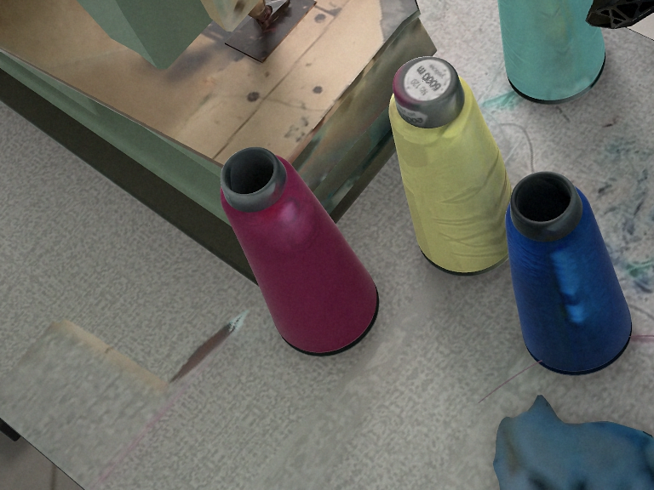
Measure pixel (288, 2) to the blue thread cone at (561, 334), straight line. Answer in centimeters.
=> 29.4 centimetres.
Need depth of the magenta thread cone at (294, 259) from the camera. Answer in centimeters.
=> 80.4 centimetres.
How far does the blue thread cone at (561, 334) lie from the point of view of this shot (centimeters)?
=> 79.4 centimetres.
